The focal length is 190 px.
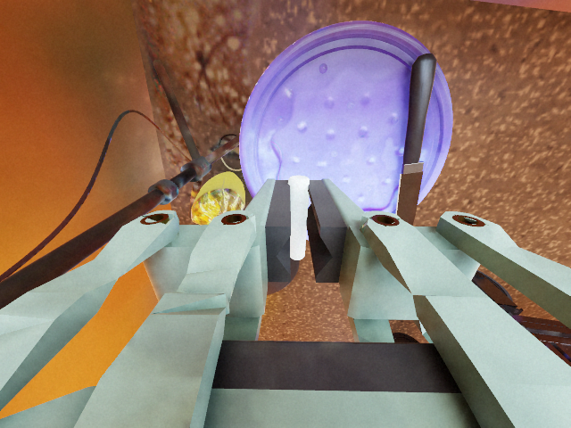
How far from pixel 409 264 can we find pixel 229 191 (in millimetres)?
367

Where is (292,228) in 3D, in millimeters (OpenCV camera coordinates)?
(3, 8, 101)

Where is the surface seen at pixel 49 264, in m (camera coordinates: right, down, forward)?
(-0.154, 0.033, 0.127)

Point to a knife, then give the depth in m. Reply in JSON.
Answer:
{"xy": [411, 179], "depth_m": 0.214}

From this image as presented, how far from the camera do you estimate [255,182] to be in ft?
0.779

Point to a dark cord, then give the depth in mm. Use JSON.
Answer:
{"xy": [111, 135], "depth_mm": 232}

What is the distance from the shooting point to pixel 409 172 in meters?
0.209

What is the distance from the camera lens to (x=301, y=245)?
0.343 ft

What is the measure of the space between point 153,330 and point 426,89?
9.31 inches

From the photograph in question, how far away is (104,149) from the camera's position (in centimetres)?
21.8

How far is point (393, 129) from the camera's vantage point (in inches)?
7.92

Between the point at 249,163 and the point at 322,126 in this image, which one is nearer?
the point at 322,126

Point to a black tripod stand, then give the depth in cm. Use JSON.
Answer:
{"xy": [25, 280], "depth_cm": 11.5}

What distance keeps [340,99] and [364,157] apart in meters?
0.065

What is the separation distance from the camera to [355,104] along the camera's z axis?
7.60 inches

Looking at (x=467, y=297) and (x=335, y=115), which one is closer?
(x=467, y=297)

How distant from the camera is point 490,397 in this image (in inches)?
0.67

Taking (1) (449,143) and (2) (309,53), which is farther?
(1) (449,143)

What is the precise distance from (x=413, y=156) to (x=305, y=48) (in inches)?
5.74

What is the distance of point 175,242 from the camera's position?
0.046 meters
